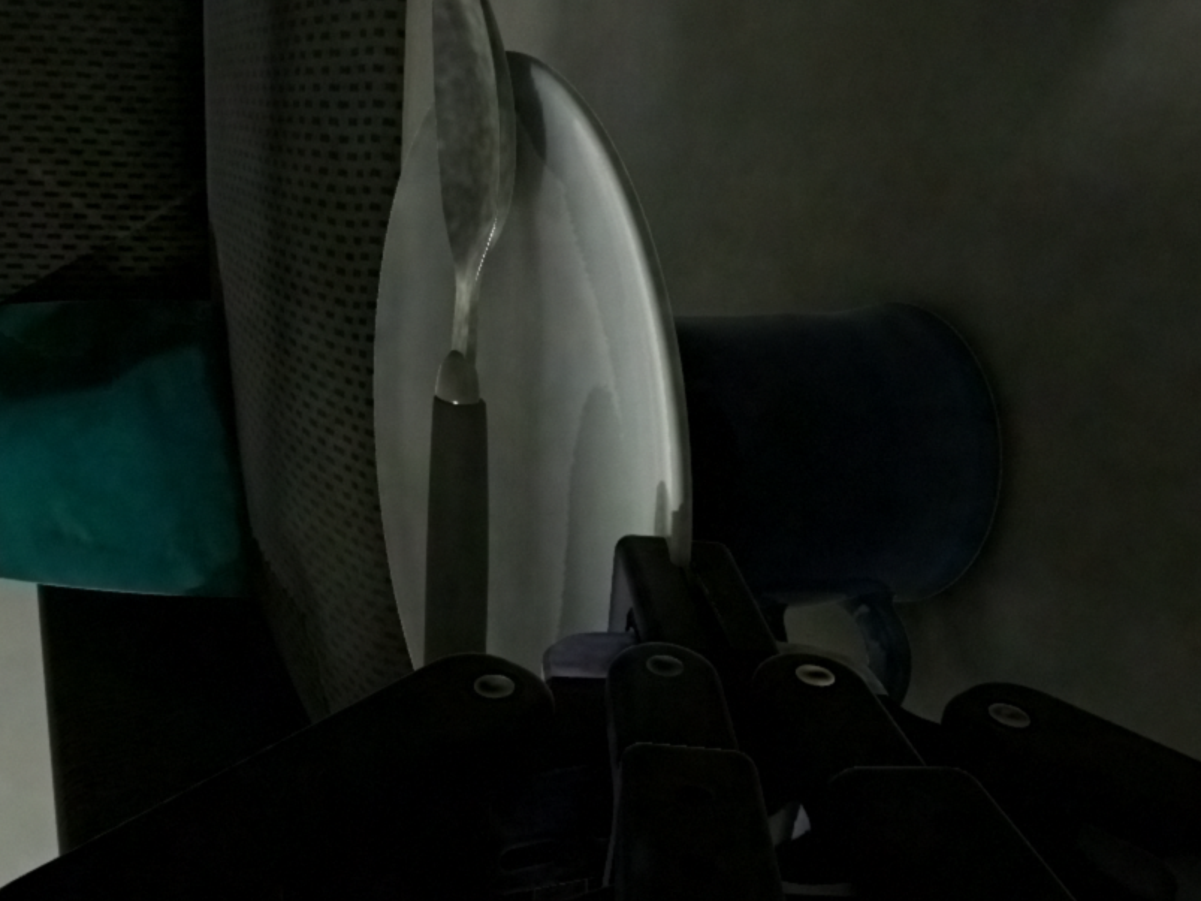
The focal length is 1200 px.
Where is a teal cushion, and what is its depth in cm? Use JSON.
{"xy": [121, 508], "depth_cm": 96.4}
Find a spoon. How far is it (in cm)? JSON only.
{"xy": [470, 225], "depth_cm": 21.1}
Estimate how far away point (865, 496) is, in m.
0.215
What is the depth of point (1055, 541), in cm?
21.4
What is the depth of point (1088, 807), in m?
0.112
